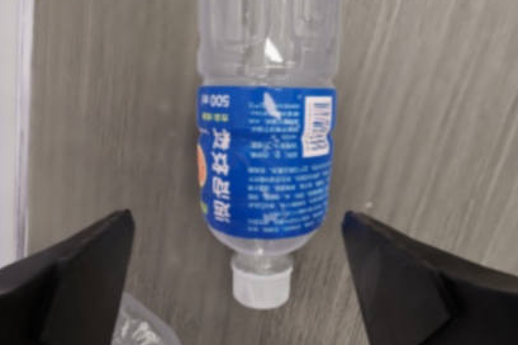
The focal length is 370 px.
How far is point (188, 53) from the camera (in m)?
0.214
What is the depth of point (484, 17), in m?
0.171
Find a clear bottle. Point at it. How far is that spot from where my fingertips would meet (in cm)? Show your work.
Where the fingertips would meet: pixel (235, 207), depth: about 14.5 cm
Clear bottle: pixel (271, 32), depth: about 13.8 cm
Ahead = object depth - fingertip depth = 13.8 - 14.5 = -0.7 cm
Right of the fingertips: about 1.3 cm
Down from the fingertips: about -6.5 cm
Distance = sqrt(ahead^2 + right^2 + down^2) = sqrt((-0.7)^2 + 1.3^2 + (-6.5)^2) = 6.7 cm
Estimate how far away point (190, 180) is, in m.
0.232
